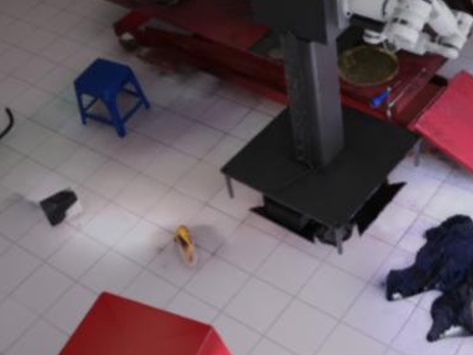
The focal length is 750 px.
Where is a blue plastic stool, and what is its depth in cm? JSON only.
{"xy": [105, 75], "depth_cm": 353.7}
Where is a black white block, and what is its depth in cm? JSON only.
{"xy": [66, 206], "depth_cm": 323.2}
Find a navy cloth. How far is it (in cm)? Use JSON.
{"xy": [456, 273], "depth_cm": 274.3}
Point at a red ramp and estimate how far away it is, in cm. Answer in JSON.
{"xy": [454, 129], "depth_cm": 311.8}
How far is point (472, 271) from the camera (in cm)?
273.0
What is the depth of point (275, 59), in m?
3.303
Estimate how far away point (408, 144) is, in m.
2.855
